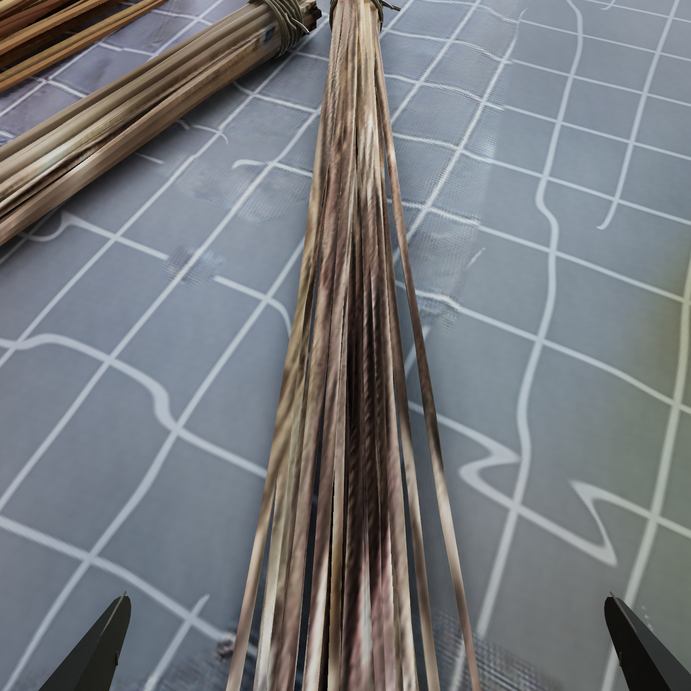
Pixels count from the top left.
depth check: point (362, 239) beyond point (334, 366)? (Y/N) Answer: Y
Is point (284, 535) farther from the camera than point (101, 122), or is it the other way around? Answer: point (101, 122)
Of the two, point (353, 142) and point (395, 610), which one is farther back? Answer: point (353, 142)
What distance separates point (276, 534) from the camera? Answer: 153 mm
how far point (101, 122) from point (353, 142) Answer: 124 mm
